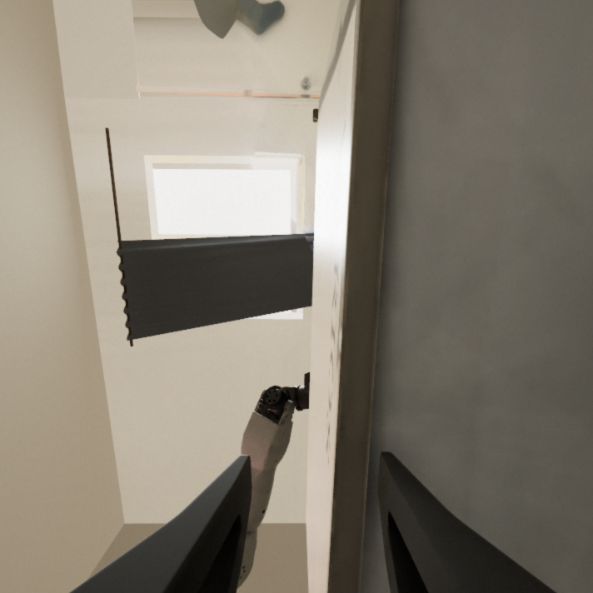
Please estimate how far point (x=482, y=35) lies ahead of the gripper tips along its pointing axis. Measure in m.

That'd be 0.041 m.

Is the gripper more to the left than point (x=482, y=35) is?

Yes

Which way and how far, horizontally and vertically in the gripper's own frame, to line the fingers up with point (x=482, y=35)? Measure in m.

Move the gripper 0.049 m to the right and 0.122 m up.

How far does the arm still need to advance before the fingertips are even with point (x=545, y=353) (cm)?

Close to 2.8 cm.

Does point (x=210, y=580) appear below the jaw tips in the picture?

Yes.

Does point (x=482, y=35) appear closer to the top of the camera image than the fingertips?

Yes.

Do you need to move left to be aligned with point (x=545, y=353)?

No

